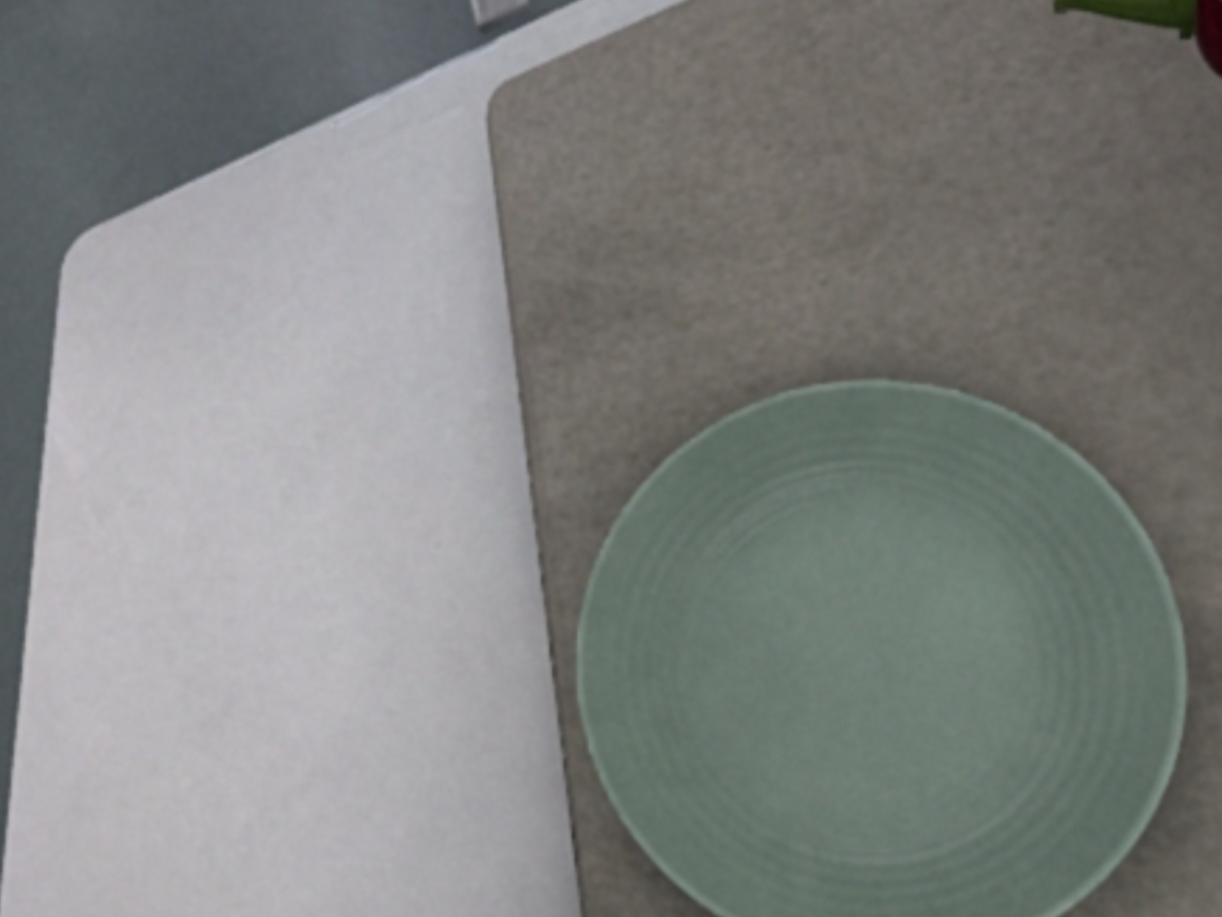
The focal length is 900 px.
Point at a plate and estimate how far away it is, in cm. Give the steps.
Pixel: (962, 705)
Endpoints: (667, 458), (1095, 887)
Span in pixels = √((1095 − 667)² + (887 − 458)²) = 606 px
Actual span ≈ 19.5 cm
Distance = focal length × actual span ÷ span in pixels = 900 × 19.5 ÷ 606 = 29.0 cm
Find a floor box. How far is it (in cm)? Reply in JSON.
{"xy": [514, 1], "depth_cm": 165.3}
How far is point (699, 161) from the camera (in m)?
0.426
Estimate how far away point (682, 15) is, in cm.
46.1
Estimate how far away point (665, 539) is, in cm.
35.3
